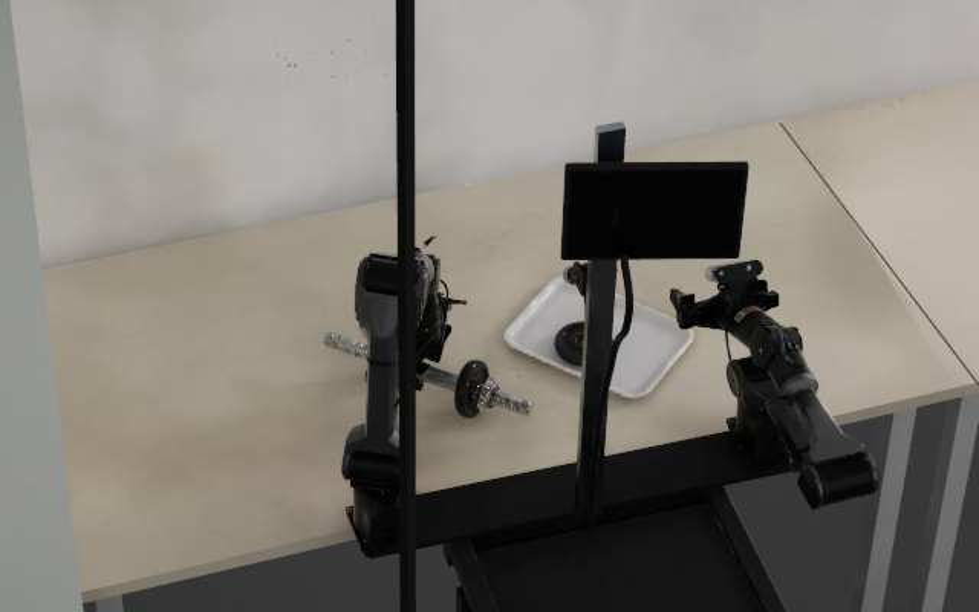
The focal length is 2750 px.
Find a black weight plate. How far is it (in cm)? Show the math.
Position in the image: (465, 392)
Edge pixels: (462, 417), (478, 359)
Apparent span = √((478 − 462)² + (417 − 359)²) = 60 px
Real span ≈ 9.2 cm
Distance from the camera = focal length × real span ÷ apparent span = 2750 × 9.2 ÷ 60 = 421.7 cm
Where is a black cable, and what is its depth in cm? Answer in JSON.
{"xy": [603, 403], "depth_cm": 388.7}
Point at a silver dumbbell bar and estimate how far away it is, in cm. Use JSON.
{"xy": [358, 351], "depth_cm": 429.7}
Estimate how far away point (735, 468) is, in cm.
415.2
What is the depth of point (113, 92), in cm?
431.9
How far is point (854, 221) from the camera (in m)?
4.629
